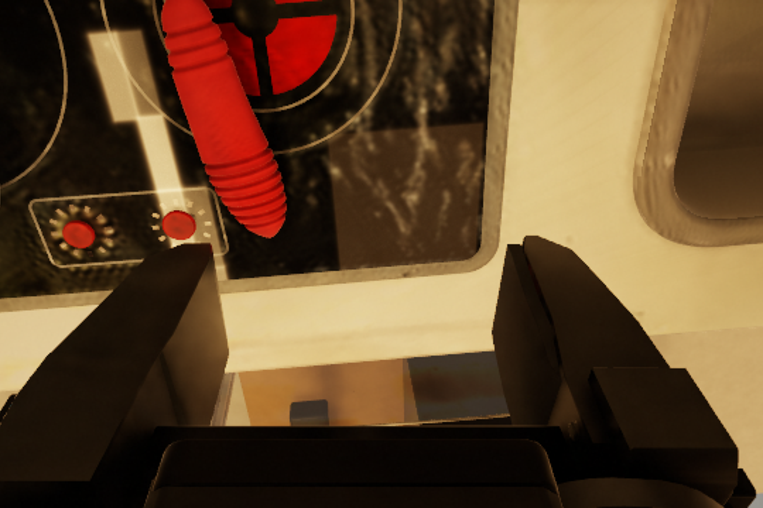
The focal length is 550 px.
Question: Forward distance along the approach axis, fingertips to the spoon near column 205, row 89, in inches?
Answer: About 2.9 inches, forward only.

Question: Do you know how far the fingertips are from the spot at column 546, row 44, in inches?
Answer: Around 4.8 inches to the spot at column 546, row 44.

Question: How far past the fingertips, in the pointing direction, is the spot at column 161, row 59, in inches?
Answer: It's 3.6 inches.

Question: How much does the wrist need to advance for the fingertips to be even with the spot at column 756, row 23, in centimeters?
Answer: It's 17.4 centimeters.

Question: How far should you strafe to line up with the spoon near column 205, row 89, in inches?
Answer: Roughly 1.7 inches left for the spoon near column 205, row 89.

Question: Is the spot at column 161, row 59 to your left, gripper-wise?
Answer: yes

